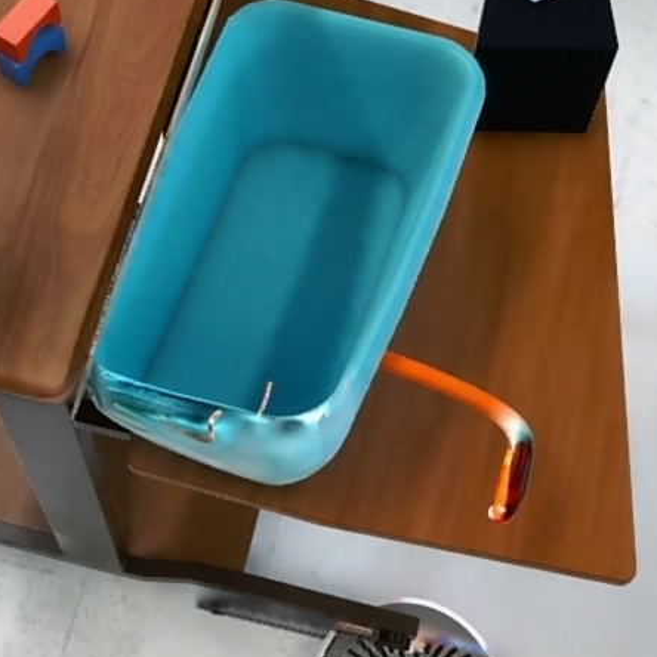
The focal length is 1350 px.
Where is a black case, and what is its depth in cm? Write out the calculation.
Pixel: (537, 89)
Edges: (475, 44), (618, 48)
Apparent size = √((618 - 475)² + (48 - 44)²) = 143 px
Actual size ≈ 13.0 cm
Depth = focal length · actual size / apparent size = 1350 · 13.0 / 143 = 122.7 cm
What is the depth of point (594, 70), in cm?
125.9
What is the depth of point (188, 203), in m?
1.231
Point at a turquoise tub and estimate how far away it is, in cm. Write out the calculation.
Pixel: (304, 312)
Edges: (295, 482), (404, 28)
Apparent size = √((404 - 295)² + (482 - 28)²) = 467 px
Actual size ≈ 41.8 cm
Depth = focal length · actual size / apparent size = 1350 · 41.8 / 467 = 120.8 cm
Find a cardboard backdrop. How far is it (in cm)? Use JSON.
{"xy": [135, 227], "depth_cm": 97.0}
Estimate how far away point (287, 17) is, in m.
1.226
